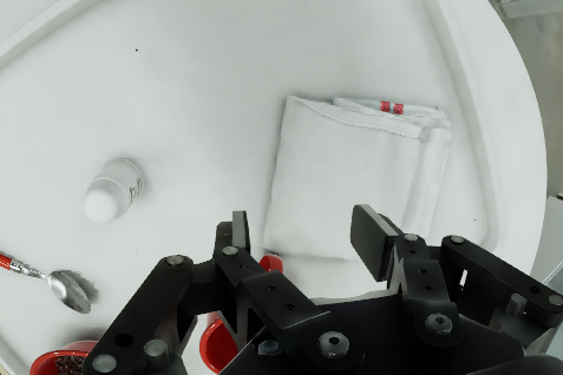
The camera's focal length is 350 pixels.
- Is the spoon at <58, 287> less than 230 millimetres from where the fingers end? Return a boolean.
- False
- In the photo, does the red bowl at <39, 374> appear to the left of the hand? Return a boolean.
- True
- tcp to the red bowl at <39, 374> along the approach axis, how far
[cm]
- 8.4 centimetres.
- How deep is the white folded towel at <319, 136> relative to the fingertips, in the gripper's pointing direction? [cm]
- 14.0 centimetres.
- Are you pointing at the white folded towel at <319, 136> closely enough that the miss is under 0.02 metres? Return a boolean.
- False
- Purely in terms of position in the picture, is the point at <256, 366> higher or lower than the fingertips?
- Lower.
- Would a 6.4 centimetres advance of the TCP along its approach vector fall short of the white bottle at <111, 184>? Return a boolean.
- True
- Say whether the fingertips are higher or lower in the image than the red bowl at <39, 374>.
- Higher.
